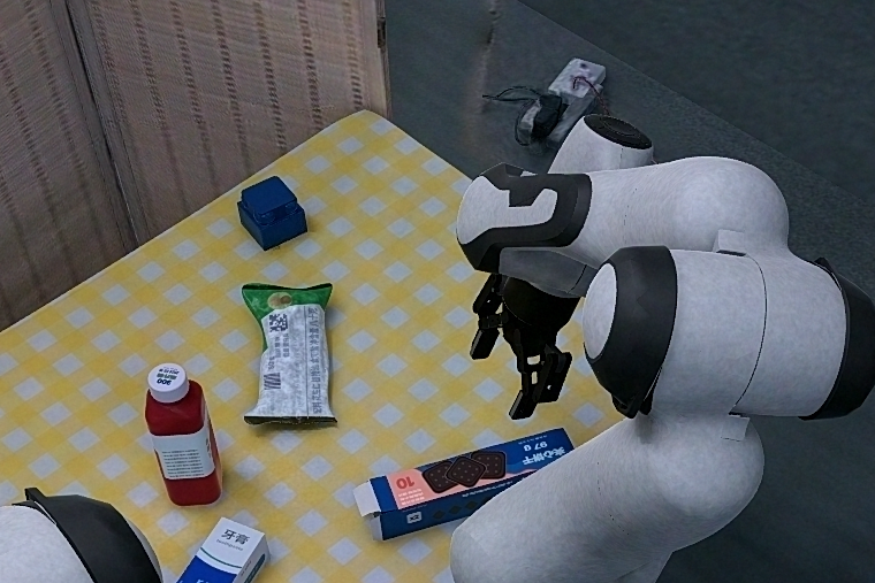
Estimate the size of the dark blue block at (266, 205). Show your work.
Actual span ≈ 8.2 cm
Edges: (256, 183), (284, 242)
Span in the image = √((284 - 256)² + (242 - 183)²) = 65 px
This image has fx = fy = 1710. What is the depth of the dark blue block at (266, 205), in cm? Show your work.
Distance from the camera = focal length · actual span / span in the image = 1710 · 8.2 / 65 = 215.7 cm
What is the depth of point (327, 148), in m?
2.311
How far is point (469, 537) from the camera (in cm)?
142.2
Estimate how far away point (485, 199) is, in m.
1.509
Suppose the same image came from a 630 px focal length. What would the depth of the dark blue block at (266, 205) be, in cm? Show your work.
Distance from the camera = focal length · actual span / span in the image = 630 · 8.2 / 65 = 79.5 cm
